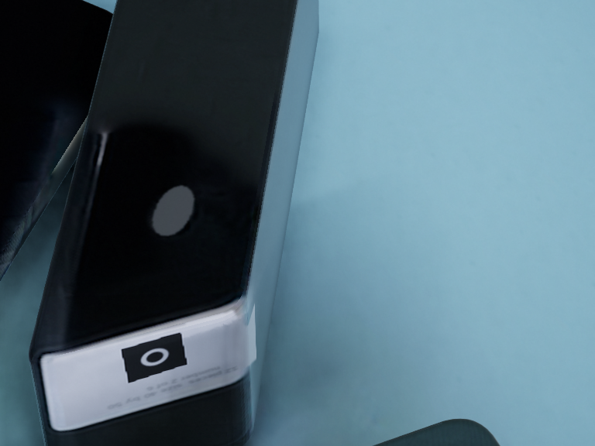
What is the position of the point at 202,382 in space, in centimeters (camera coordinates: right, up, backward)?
(-2.3, -3.8, -51.7)

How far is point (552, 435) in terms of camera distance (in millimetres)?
544

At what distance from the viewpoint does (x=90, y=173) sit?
20.80 inches

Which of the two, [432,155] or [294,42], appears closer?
[294,42]

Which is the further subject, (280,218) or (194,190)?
(280,218)

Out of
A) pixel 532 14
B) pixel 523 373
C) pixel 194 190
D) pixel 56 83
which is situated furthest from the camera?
pixel 532 14

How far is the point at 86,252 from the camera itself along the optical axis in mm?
512

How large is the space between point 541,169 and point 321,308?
0.255 ft

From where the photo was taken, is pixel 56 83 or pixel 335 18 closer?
pixel 56 83

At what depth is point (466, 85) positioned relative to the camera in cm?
62.7

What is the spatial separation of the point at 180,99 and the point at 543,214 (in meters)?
0.112

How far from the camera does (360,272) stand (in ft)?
1.910

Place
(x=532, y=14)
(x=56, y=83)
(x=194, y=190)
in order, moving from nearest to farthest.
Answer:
(x=194, y=190) < (x=56, y=83) < (x=532, y=14)

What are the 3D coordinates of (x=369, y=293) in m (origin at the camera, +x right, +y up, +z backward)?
(0.019, -0.019, -0.577)

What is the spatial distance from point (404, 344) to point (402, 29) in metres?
0.118

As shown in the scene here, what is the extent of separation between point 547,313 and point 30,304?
0.137m

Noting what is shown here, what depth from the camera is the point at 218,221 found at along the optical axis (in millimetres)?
517

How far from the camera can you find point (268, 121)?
1.763 ft

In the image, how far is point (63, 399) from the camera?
50.6 centimetres

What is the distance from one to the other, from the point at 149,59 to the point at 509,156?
0.114 m

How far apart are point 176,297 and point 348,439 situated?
7.0cm

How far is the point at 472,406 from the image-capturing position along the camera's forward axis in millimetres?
551

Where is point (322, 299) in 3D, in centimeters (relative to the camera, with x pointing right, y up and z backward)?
(0.7, -2.0, -57.6)
